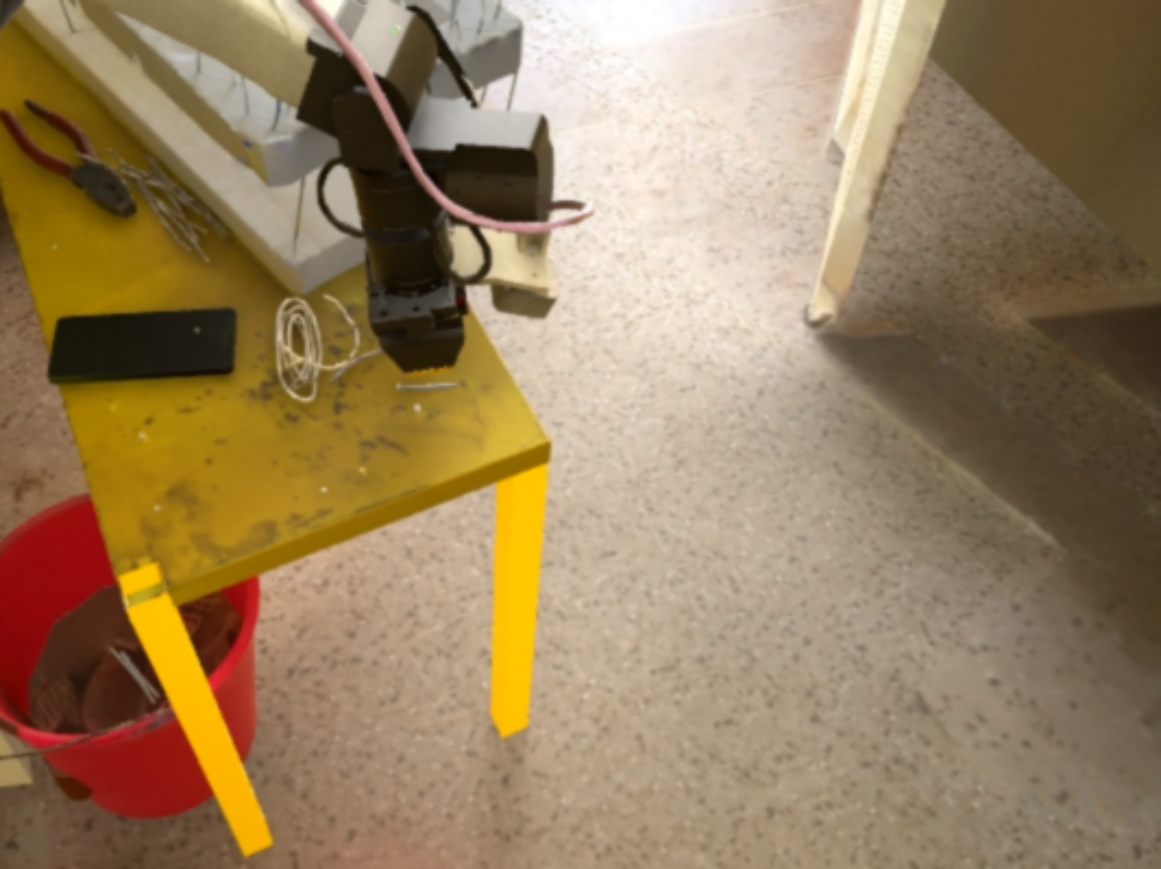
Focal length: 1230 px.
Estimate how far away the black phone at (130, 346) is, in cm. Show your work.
Physical span ~ 14.7 cm
Opposite edges: (50, 351), (237, 340)
Span in pixels = sqrt((237 - 50)**2 + (351 - 340)**2) = 187 px
Distance from the camera = focal length * physical span / span in pixels = 1230 * 14.7 / 187 = 96.7 cm
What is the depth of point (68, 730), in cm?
117.4
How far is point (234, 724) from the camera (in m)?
1.193
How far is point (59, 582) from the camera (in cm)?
123.9
